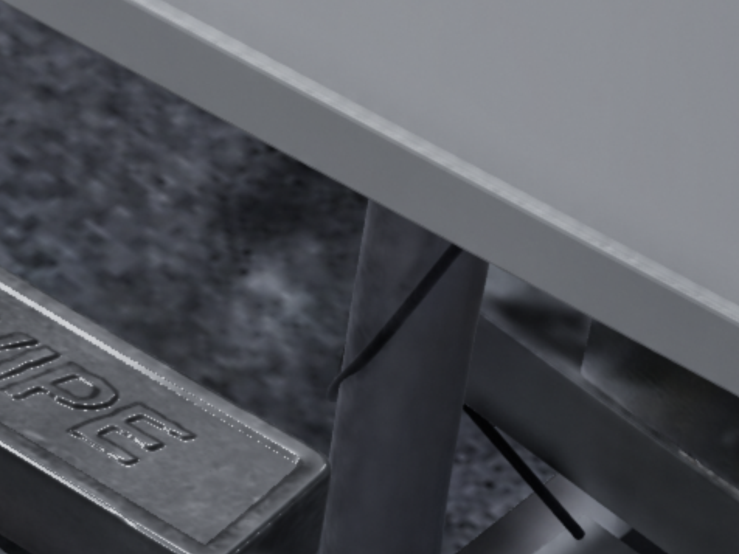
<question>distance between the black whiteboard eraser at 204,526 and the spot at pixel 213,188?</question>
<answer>about 48.5 inches</answer>
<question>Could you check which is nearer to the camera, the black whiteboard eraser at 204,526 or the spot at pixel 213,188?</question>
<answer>the black whiteboard eraser at 204,526</answer>
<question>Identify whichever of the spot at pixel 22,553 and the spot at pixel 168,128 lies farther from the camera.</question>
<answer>the spot at pixel 168,128</answer>
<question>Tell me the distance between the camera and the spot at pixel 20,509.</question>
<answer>about 46.4 inches</answer>
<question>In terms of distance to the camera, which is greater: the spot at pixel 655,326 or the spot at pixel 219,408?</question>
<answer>the spot at pixel 219,408</answer>
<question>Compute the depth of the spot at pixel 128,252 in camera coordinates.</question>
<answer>about 92.9 inches</answer>
